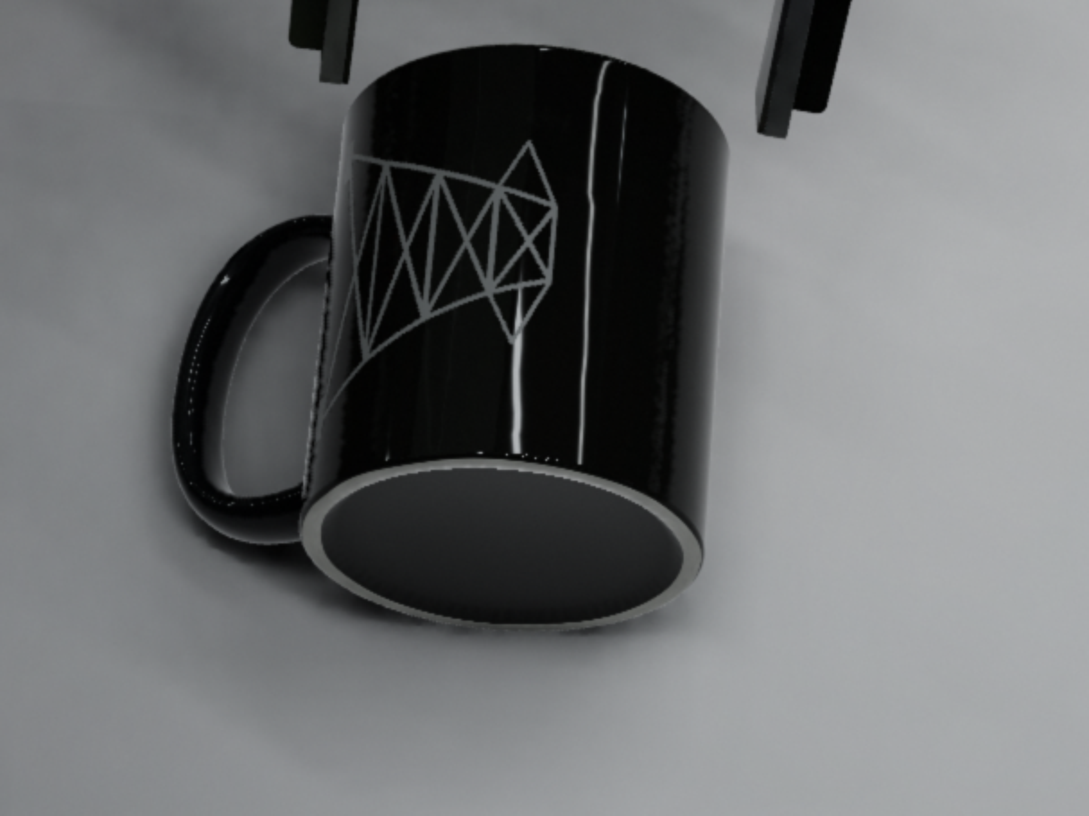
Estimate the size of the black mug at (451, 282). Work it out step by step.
True span ≈ 12.1 cm
Edge pixels: (429, 620), (467, 46)
Span in pixels = √((467 − 429)² + (620 − 46)²) = 575 px
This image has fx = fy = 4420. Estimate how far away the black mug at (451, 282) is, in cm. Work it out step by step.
Depth = focal length × true span / span in pixels = 4420 × 12.1 / 575 = 93.0 cm
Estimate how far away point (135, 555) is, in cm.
94.2
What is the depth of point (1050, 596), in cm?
94.7
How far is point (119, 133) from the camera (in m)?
0.993
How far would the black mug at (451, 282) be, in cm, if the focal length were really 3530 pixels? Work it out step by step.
Depth = focal length × true span / span in pixels = 3530 × 12.1 / 575 = 74.3 cm
